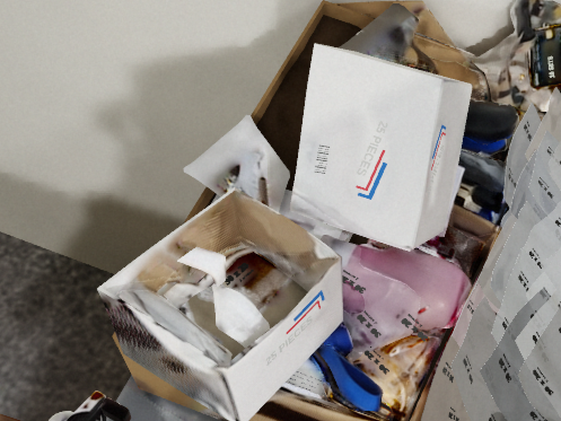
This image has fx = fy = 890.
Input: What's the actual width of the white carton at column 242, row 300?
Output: 16.8 cm.
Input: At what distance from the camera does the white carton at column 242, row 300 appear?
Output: 68.8 cm.
